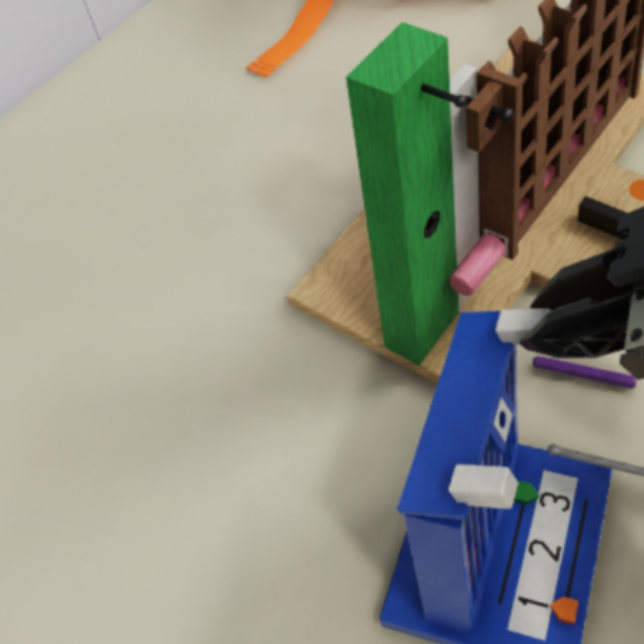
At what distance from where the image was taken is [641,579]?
0.556 metres

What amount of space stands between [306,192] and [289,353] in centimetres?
15.3

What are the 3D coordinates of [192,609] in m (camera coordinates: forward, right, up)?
(0.582, -0.074, -0.162)

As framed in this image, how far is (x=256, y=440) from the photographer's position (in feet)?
2.102

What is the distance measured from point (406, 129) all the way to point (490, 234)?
153mm

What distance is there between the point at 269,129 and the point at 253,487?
0.329 meters

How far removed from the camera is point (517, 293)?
669 millimetres

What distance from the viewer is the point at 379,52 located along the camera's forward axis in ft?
1.556

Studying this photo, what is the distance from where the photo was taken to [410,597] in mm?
554

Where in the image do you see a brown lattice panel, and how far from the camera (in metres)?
(606, 23), 0.586 metres

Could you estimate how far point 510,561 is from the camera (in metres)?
0.556

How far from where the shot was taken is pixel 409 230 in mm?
537

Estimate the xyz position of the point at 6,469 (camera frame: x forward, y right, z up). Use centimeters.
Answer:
(65.3, -20.4, -9.3)

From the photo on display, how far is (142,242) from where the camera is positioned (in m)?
0.757

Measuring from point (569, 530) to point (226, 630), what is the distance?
7.92 inches
